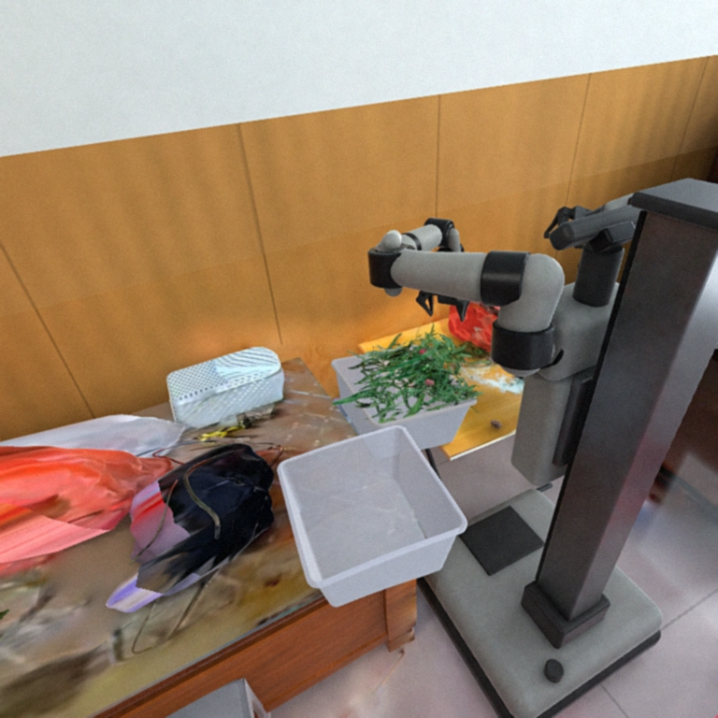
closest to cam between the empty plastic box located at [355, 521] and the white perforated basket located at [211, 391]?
The empty plastic box, it seems.
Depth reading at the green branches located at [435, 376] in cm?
116.6 centimeters.
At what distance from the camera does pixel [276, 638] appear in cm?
Depth: 97.4 centimeters.
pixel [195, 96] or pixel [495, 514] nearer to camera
Pixel [195, 96], by the look of it.
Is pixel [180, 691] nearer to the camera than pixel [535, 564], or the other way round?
Pixel [180, 691] sits closer.
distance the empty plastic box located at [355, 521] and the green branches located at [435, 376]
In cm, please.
It comes to 39.9 centimeters.
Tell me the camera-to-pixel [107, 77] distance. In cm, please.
Estimated at 101.1 centimeters.
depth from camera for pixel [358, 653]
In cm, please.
Around 120.1 centimeters.
